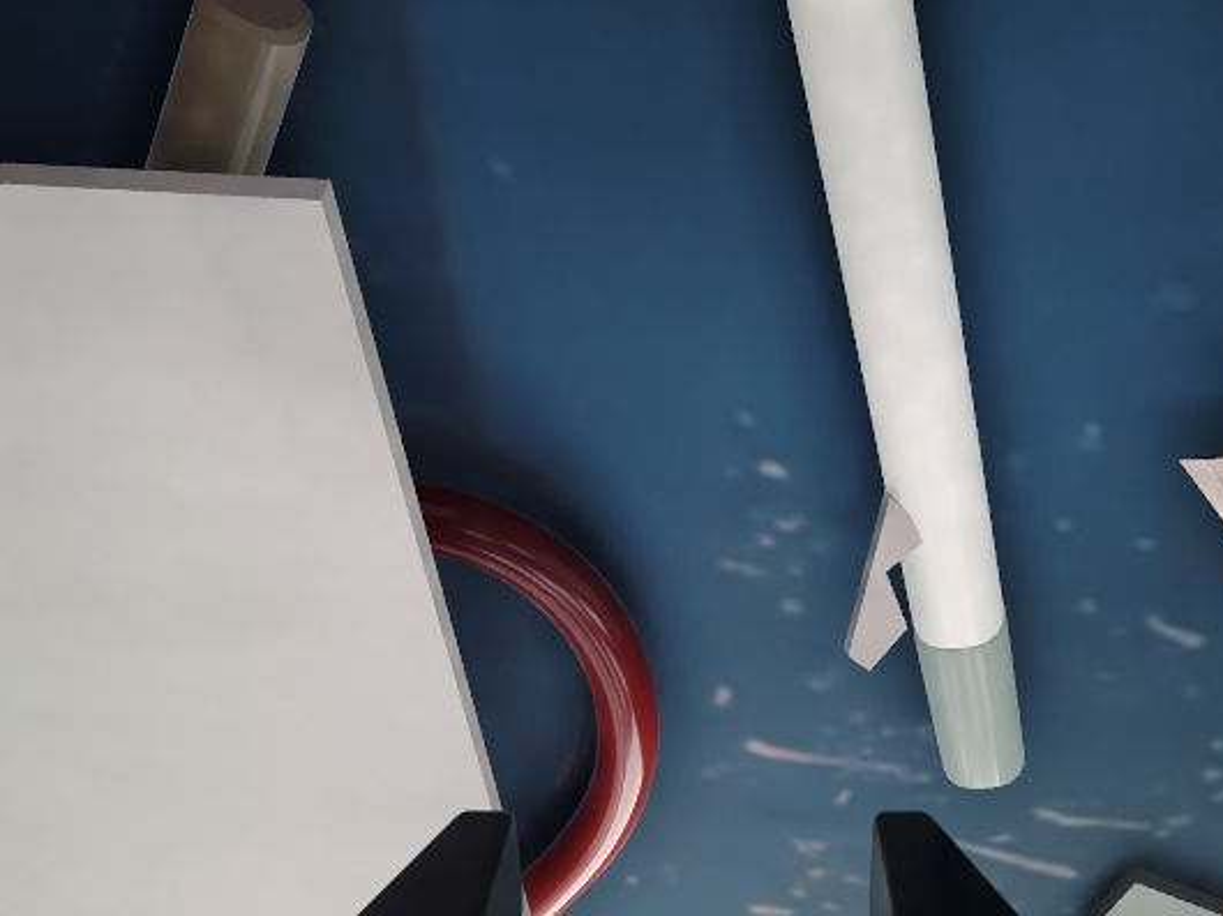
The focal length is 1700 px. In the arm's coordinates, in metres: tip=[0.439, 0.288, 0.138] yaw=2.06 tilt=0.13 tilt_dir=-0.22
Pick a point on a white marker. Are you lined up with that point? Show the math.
White marker: at (843, 91)
Spot straight below the gripper: (768, 277)
Gap right in the picture ≈ 0.007 m
Gap up in the picture ≈ 0.029 m
Picture right, in the arm's axes = (cos(yaw), sin(yaw)) = (cos(2.06), sin(2.06)) = (-0.470, 0.883)
Picture up, in the arm's axes = (-sin(yaw), cos(yaw)) = (-0.883, -0.470)
Move = gap right · picture right + gap up · picture up = 0.007 · (-0.470, 0.883) + 0.029 · (-0.883, -0.470) = (-0.029, -0.007) m
Goal = tip + move = (0.439, 0.288) + (-0.029, -0.007) = (0.410, 0.281) m
Distance to move = √((-0.029)² + (-0.007)²) = 0.030 m
Lined up (within 0.02 m)? 0.030 ≥ 0.02, so no
